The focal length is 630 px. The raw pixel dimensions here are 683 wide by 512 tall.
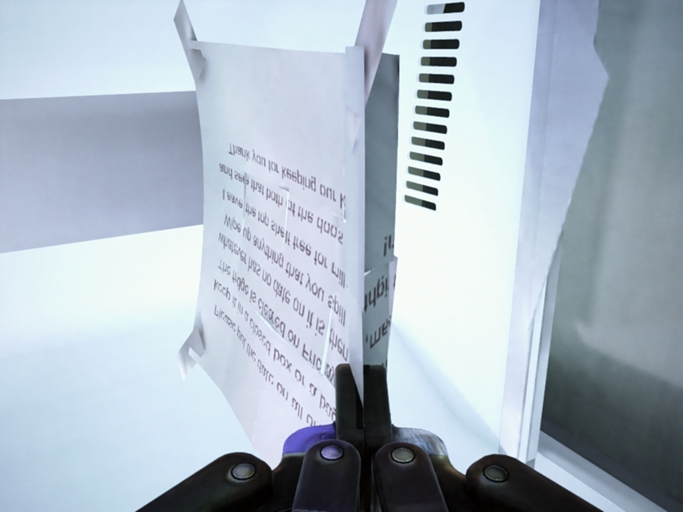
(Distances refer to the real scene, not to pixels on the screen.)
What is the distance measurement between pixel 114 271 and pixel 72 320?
0.191 feet

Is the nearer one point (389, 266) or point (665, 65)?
point (389, 266)

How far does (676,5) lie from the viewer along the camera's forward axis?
1.999 feet

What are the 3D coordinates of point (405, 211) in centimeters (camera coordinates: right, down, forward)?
(6.5, -4.6, 64.3)

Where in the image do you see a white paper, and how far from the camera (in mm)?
[355, 91], 146 mm

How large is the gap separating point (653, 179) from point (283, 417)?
0.520 m

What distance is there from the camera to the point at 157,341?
0.599 m

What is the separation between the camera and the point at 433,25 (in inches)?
35.38

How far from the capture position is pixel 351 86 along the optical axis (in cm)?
14.9

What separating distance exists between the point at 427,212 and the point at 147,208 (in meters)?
0.263

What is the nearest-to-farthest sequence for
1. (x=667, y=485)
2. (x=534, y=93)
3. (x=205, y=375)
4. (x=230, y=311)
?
(x=230, y=311), (x=534, y=93), (x=205, y=375), (x=667, y=485)

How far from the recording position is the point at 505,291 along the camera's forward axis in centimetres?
54.6

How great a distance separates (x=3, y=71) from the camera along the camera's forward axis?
0.477 m

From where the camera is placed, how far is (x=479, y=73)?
1.735ft

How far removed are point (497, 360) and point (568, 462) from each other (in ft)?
0.410

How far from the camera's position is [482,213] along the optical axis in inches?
21.79

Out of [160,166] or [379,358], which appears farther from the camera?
[160,166]

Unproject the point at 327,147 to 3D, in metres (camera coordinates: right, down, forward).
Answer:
(-0.006, -0.043, 0.253)
